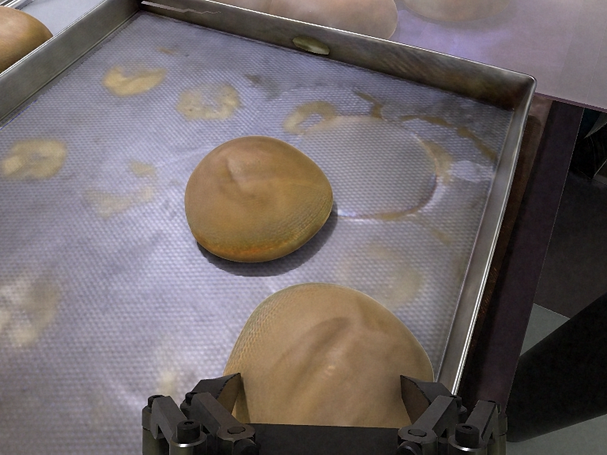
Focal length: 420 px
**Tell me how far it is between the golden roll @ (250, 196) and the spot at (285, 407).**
14.1cm

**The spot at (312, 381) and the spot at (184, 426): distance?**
10.2cm

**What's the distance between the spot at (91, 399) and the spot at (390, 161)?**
28.3cm

